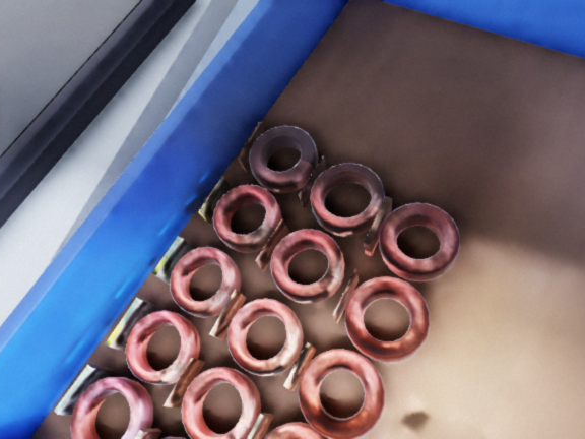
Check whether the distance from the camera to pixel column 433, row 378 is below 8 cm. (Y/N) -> N
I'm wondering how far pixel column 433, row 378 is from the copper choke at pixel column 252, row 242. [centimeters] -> 10.7 cm
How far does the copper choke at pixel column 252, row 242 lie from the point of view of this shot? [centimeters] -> 23.6 cm
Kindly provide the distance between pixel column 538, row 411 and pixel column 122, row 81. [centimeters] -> 31.4 cm
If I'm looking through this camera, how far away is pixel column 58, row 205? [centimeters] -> 29.9 cm
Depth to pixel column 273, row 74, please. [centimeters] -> 28.2 cm
